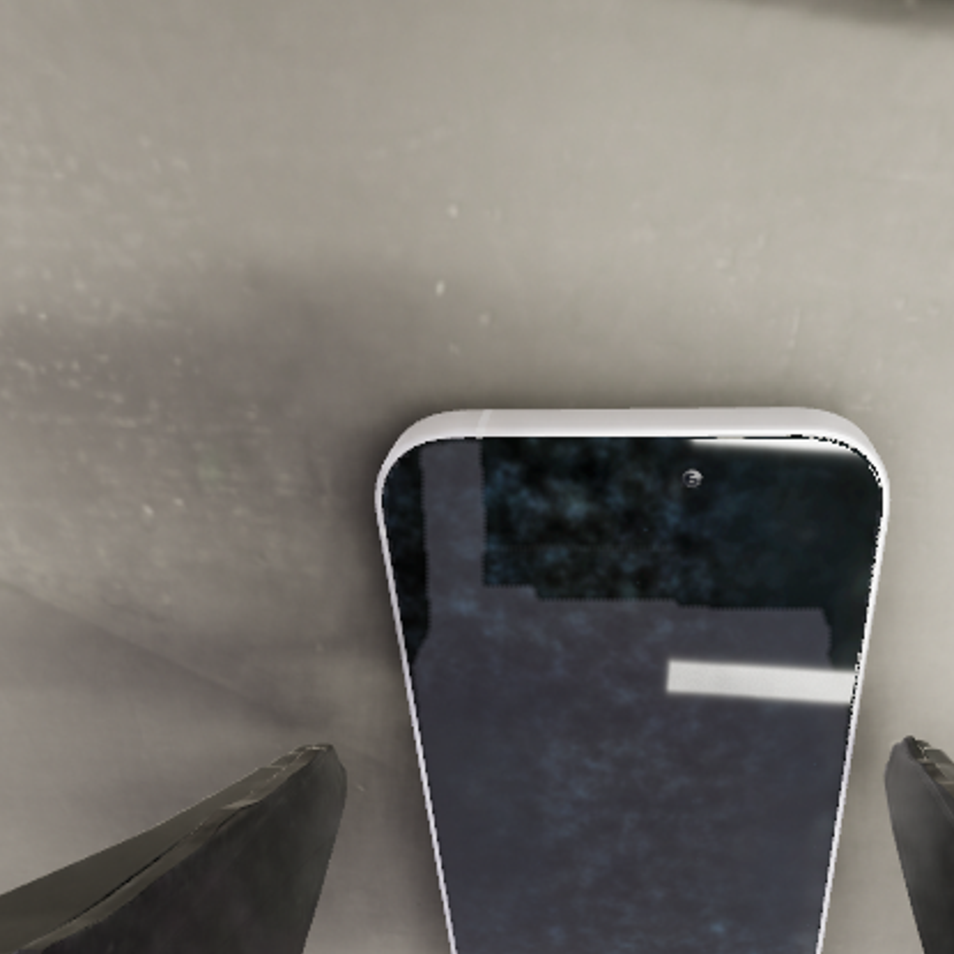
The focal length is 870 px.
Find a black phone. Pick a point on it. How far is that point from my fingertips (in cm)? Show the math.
Where the fingertips would meet: at (605, 728), depth ≈ 13.6 cm
Black phone: at (555, 612), depth ≈ 12.8 cm
Ahead = object depth − fingertip depth = 12.8 − 13.6 = -0.8 cm
Right of the fingertips ≈ -0.7 cm
Down from the fingertips ≈ -1.9 cm
Straight-line distance = √(ahead² + right² + down²) = √((-0.8)² + (-0.7)² + (-1.9)²) = 2.2 cm
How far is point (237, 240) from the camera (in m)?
0.115
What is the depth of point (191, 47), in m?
0.104
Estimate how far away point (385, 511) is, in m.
0.121
